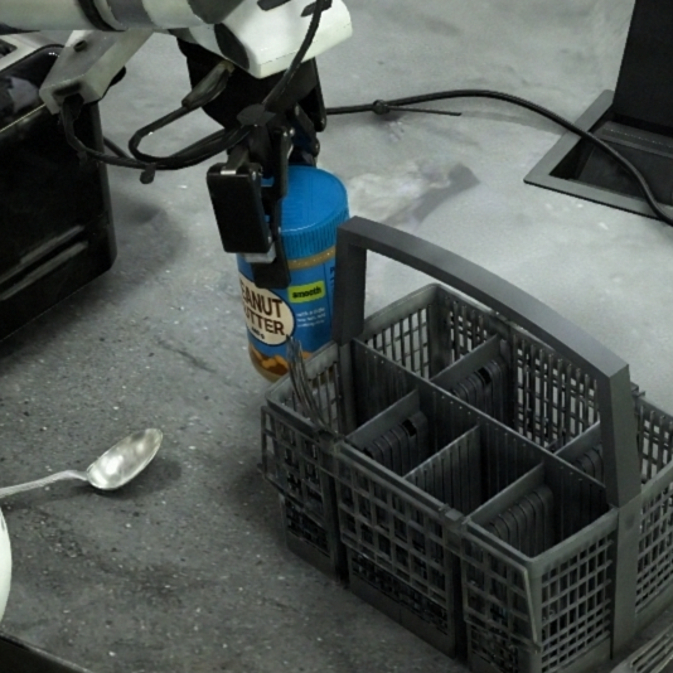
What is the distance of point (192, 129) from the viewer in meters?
1.976

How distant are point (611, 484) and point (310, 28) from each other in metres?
0.301

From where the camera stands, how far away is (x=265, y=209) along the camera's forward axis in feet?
5.096

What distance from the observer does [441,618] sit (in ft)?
4.931

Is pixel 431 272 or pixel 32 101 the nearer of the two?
pixel 431 272

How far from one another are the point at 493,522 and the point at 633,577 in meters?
0.088

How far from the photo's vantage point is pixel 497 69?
2018 millimetres

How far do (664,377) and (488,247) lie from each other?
7.39 inches

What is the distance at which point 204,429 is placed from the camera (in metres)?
1.695

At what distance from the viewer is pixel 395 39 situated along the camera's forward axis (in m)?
2.062

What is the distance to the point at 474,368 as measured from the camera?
5.160 ft

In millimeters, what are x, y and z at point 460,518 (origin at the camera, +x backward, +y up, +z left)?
(-1435, -100, -68)

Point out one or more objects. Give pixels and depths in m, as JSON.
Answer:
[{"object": "grey cutlery basket", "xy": [475, 502], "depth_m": 1.542}, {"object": "silver spoon", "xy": [143, 449], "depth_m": 1.656}]

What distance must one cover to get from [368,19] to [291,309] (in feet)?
1.806

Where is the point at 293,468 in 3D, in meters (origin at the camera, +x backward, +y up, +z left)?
(-1.554, -0.079, 0.026)

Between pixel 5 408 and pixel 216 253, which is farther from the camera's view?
pixel 216 253

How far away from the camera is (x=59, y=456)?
1681 mm

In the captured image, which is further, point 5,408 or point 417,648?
point 5,408
